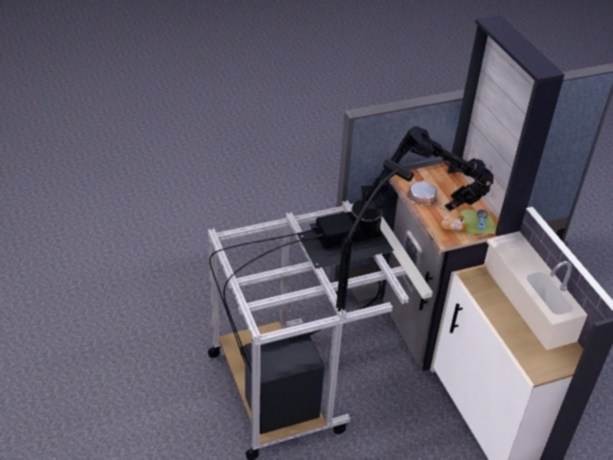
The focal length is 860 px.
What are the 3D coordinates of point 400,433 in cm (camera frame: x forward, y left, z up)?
(285.6, -31.2, -67.2)

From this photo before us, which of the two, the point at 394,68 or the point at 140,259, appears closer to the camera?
the point at 140,259

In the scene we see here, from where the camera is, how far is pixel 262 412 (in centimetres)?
264.8

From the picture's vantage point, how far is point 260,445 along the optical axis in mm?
2713

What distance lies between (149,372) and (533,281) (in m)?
1.331

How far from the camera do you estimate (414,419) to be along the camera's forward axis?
2.901 meters

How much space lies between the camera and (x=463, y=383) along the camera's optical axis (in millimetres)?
2828

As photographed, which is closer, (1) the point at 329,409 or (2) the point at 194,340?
(1) the point at 329,409

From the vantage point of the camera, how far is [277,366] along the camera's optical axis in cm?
259.7

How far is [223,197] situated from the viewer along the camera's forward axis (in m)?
3.715

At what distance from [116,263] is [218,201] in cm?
54.1

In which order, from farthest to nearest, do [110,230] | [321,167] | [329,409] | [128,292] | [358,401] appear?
[321,167] → [110,230] → [128,292] → [358,401] → [329,409]

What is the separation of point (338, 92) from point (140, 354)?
1889 millimetres

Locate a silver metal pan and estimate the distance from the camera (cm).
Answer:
[428, 191], 280.9 cm

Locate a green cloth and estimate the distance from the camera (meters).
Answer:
(489, 229), 2.708 meters

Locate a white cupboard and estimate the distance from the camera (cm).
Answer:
(492,420), 267.8 cm

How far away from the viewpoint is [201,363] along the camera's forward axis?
3.037 meters

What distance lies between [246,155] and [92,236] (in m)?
0.826

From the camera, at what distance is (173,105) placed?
421.6cm

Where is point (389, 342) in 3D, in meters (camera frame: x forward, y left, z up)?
(3.148, -0.302, -0.410)
